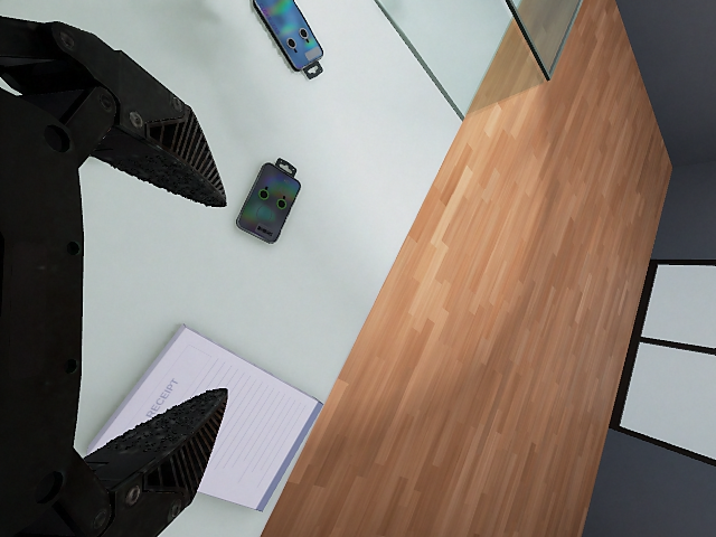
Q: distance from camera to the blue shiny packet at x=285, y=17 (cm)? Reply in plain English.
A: From where the picture was taken, the blue shiny packet at x=285, y=17 is about 42.2 cm away.
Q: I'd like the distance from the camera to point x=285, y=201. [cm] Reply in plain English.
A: Seen from the camera, point x=285, y=201 lies at a depth of 43.0 cm.
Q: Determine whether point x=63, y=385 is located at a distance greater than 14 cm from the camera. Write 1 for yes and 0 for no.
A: 0
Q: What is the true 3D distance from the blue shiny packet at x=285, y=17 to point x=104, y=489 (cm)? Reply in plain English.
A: The straight-line distance between the blue shiny packet at x=285, y=17 and point x=104, y=489 is 50.4 cm.
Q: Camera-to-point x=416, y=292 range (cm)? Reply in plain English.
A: In this image, the depth of point x=416, y=292 is roughly 165.2 cm.
